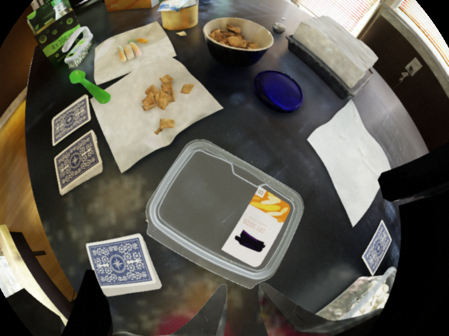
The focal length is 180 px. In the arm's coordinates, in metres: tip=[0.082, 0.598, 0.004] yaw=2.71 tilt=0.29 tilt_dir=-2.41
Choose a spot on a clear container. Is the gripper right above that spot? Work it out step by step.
Clear container: pixel (337, 310)
Where the gripper would land: (225, 259)
Gap right in the image ≈ 0.148 m
Gap up in the image ≈ -0.094 m
Image right, in the arm's axes = (cos(yaw), sin(yaw)) = (cos(2.71), sin(2.71)) = (-0.908, 0.418)
Image up, in the arm's axes = (-sin(yaw), cos(yaw)) = (-0.418, -0.908)
Move = gap right × image right + gap up × image up = 0.148 × (-0.908, 0.418) + (-0.094) × (-0.418, -0.908) = (-0.095, 0.147) m
New position = tip + move = (0.082, 0.598) + (-0.095, 0.147) = (-0.013, 0.745) m
Length of the move = √((-0.095)² + 0.147²) = 0.175 m
Lined up (within 0.02 m)? 0.175 ≥ 0.02, so no
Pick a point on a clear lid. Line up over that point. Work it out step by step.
Clear lid: pixel (224, 232)
Where the gripper would land: (225, 259)
Gap right in the image ≈ -0.001 m
Gap up in the image ≈ 0.033 m
Image right, in the arm's axes = (cos(yaw), sin(yaw)) = (cos(2.71), sin(2.71)) = (-0.908, 0.418)
Image up, in the arm's axes = (-sin(yaw), cos(yaw)) = (-0.418, -0.908)
Move = gap right × image right + gap up × image up = -0.001 × (-0.908, 0.418) + 0.033 × (-0.418, -0.908) = (-0.013, -0.030) m
New position = tip + move = (0.082, 0.598) + (-0.013, -0.030) = (0.069, 0.568) m
Length of the move = √((-0.013)² + (-0.030)²) = 0.033 m
Already lined up (within 0.02 m)? 0.033 ≥ 0.02, so no
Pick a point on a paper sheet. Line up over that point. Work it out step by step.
Paper sheet: pixel (109, 69)
Where the gripper would land: (225, 259)
Gap right in the image ≈ -0.221 m
Gap up in the image ≈ 0.299 m
Image right, in the arm's axes = (cos(yaw), sin(yaw)) = (cos(2.71), sin(2.71)) = (-0.908, 0.418)
Image up, in the arm's axes = (-sin(yaw), cos(yaw)) = (-0.418, -0.908)
Move = gap right × image right + gap up × image up = -0.221 × (-0.908, 0.418) + 0.299 × (-0.418, -0.908) = (0.076, -0.364) m
New position = tip + move = (0.082, 0.598) + (0.076, -0.364) = (0.158, 0.234) m
Length of the move = √(0.076² + (-0.364)²) = 0.372 m
Already lined up (within 0.02 m)? 0.372 ≥ 0.02, so no
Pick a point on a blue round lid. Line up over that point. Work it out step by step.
Blue round lid: pixel (287, 94)
Where the gripper would land: (225, 259)
Gap right in the image ≈ 0.102 m
Gap up in the image ≈ 0.236 m
Image right, in the arm's axes = (cos(yaw), sin(yaw)) = (cos(2.71), sin(2.71)) = (-0.908, 0.418)
Image up, in the arm's axes = (-sin(yaw), cos(yaw)) = (-0.418, -0.908)
Move = gap right × image right + gap up × image up = 0.102 × (-0.908, 0.418) + 0.236 × (-0.418, -0.908) = (-0.191, -0.172) m
New position = tip + move = (0.082, 0.598) + (-0.191, -0.172) = (-0.109, 0.426) m
Length of the move = √((-0.191)² + (-0.172)²) = 0.257 m
Already lined up (within 0.02 m)? 0.257 ≥ 0.02, so no
